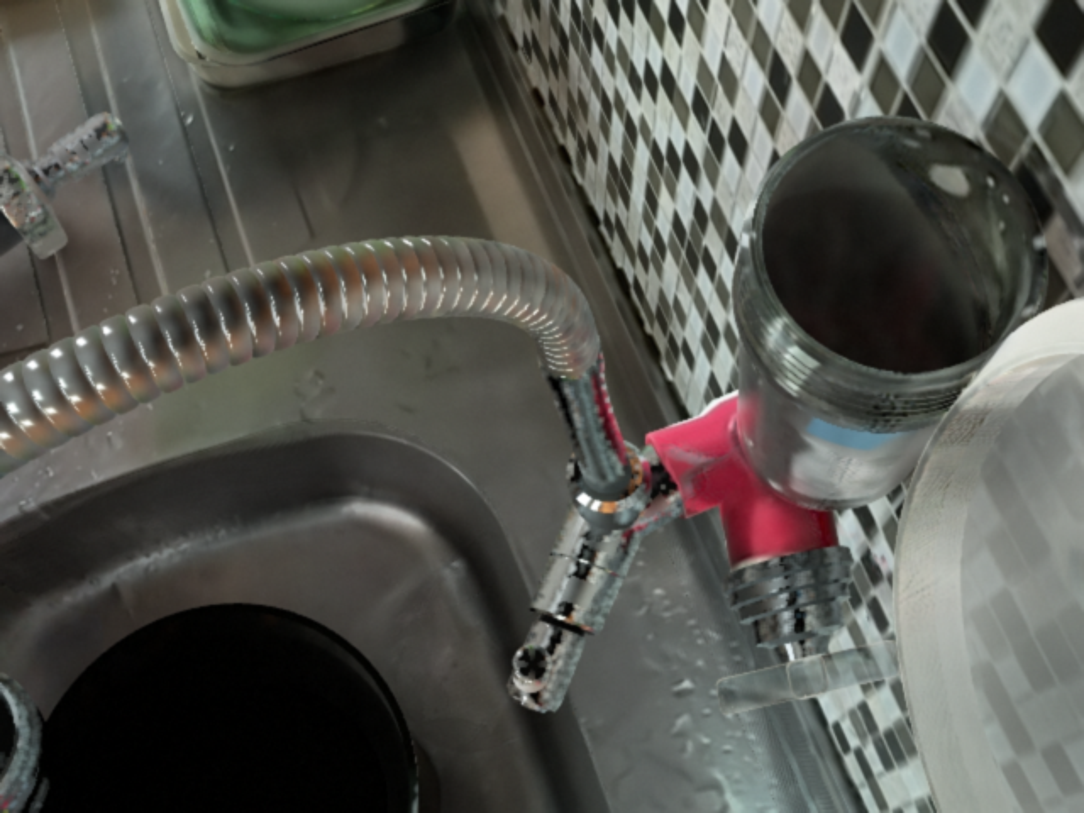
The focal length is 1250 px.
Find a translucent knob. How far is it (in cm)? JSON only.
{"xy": [820, 673], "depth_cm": 35.6}
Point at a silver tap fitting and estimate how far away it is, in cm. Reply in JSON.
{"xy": [539, 661], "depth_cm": 34.9}
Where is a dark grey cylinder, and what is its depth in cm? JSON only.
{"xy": [910, 239], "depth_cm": 32.9}
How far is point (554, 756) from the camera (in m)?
0.73
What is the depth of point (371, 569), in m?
0.79
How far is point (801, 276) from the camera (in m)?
0.35
